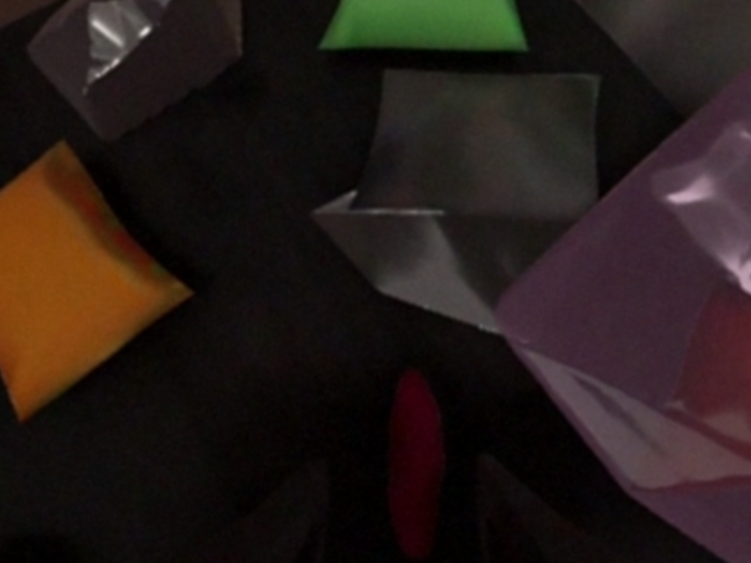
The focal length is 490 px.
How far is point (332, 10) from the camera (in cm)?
18.4
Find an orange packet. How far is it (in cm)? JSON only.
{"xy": [75, 281], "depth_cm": 13.2}
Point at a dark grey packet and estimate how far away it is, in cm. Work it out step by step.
Pixel: (450, 246)
Endpoints: (405, 300), (523, 76)
Size in the image = √((523 − 405)² + (300 − 76)²) = 253 px
True size ≈ 8.4 cm
Depth = focal length × true size / size in the image = 490 × 8.4 / 253 = 16.3 cm
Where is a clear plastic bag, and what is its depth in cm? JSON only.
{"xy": [179, 12], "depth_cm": 14.8}
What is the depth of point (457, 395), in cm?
14.6
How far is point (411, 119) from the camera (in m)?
0.158
